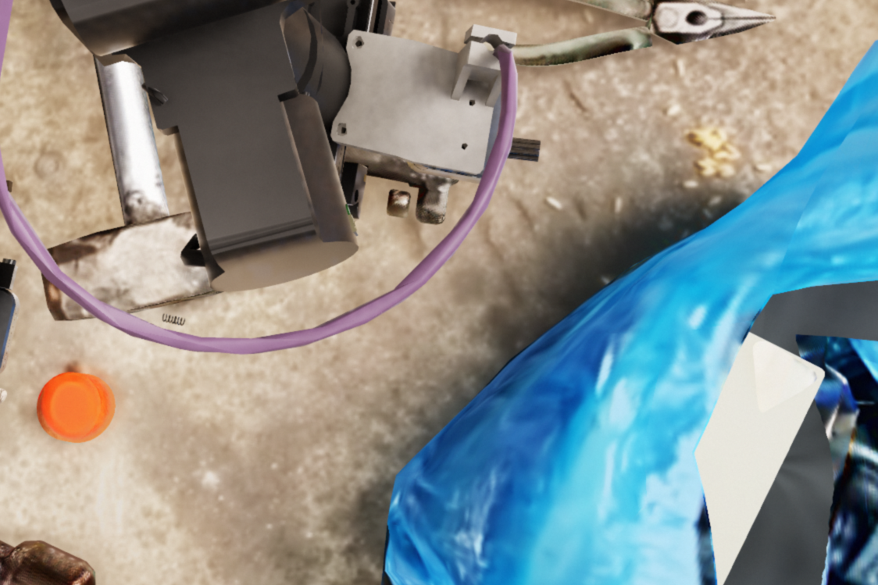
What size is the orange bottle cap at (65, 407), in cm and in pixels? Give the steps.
Physical size ≈ 4.1 cm
Edge pixels: (36, 407), (114, 407)
Size in the image = 114 − 36 = 78 px
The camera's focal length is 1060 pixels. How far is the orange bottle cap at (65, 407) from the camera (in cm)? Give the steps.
Depth = focal length × physical size ÷ size in the image = 1060 × 4.1 ÷ 78 = 55.7 cm
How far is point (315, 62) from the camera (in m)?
0.44
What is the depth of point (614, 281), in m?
0.53
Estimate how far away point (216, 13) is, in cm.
33.6
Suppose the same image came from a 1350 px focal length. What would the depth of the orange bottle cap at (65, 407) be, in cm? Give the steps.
Depth = focal length × physical size ÷ size in the image = 1350 × 4.1 ÷ 78 = 71.0 cm
